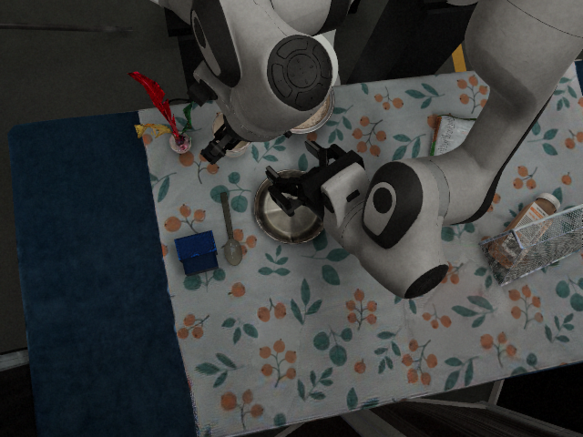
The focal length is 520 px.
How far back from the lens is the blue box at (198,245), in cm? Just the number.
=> 86.1
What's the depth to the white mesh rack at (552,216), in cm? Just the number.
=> 88.1
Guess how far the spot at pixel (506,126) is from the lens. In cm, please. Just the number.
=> 62.5
